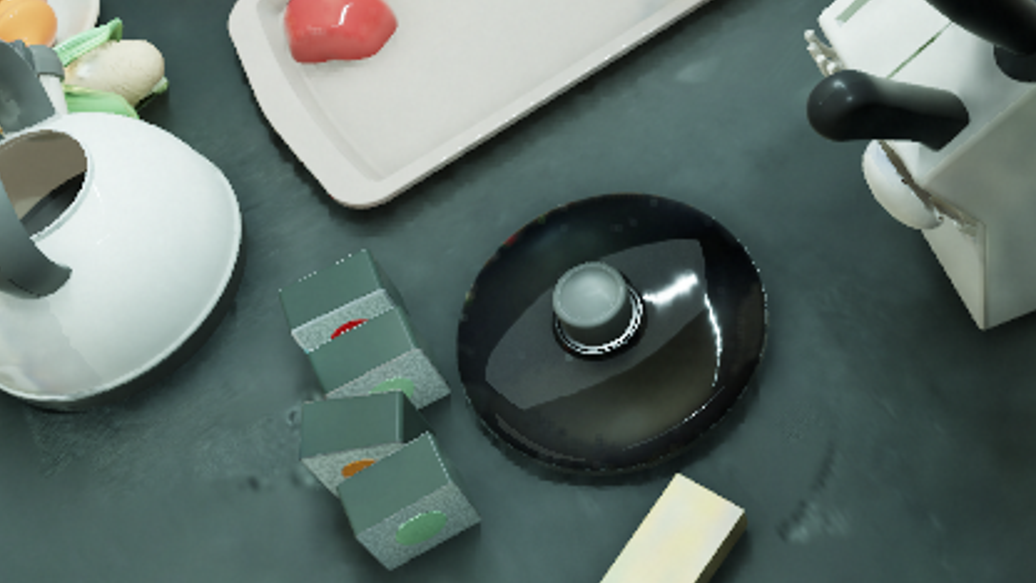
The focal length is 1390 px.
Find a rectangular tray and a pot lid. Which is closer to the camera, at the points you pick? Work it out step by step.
Rectangular tray: at (469, 13), depth ≈ 60.6 cm
Pot lid: at (564, 305), depth ≈ 47.9 cm
Comparison: 47.9 < 60.6
Answer: pot lid
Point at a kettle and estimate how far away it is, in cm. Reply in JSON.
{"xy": [46, 255], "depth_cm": 51.0}
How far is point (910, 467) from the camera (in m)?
0.449
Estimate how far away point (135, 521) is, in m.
0.516
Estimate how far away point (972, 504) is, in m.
0.437
